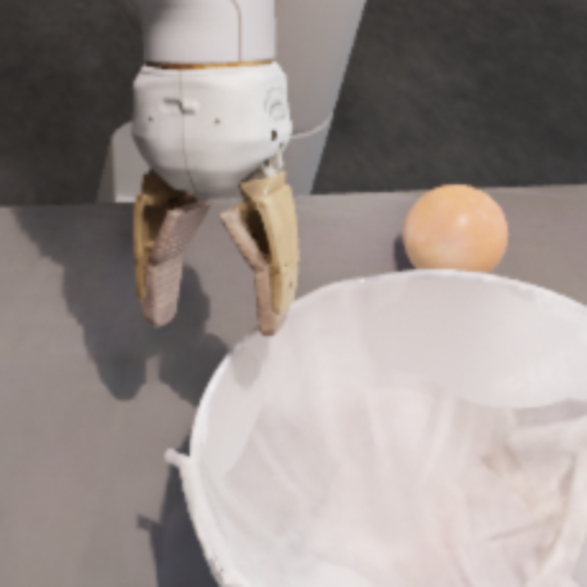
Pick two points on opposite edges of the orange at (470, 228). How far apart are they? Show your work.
Actual span ≈ 8.3 cm
Endpoints: (405, 223), (507, 232)
Apparent span = sqrt((507 - 405)^2 + (232 - 223)^2) = 102 px
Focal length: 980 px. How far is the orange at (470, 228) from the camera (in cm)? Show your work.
Distance from the camera = focal length * actual span / apparent span = 980 * 8.3 / 102 = 79.7 cm
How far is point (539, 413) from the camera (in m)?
0.68
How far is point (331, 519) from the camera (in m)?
0.66
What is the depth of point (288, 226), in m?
0.60
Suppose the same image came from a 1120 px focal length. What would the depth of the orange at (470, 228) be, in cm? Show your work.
Distance from the camera = focal length * actual span / apparent span = 1120 * 8.3 / 102 = 91.1 cm
